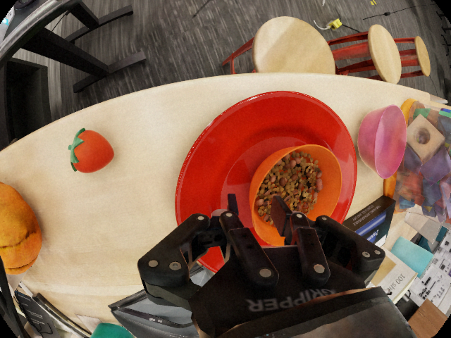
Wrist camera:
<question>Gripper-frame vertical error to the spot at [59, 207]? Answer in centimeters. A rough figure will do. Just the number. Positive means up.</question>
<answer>-2</answer>
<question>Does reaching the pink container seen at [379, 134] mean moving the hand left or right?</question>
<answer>right</answer>
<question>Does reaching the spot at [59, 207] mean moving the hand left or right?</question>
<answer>left</answer>
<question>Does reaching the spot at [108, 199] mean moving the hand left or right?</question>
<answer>left</answer>
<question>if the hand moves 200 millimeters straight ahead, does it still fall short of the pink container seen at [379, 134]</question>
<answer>nope</answer>
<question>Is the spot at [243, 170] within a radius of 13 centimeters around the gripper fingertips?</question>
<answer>yep</answer>
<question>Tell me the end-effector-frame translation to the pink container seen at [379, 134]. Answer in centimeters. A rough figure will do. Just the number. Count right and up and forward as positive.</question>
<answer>[25, 7, 10]</answer>
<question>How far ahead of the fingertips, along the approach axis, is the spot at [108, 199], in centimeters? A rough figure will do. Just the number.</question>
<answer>2</answer>
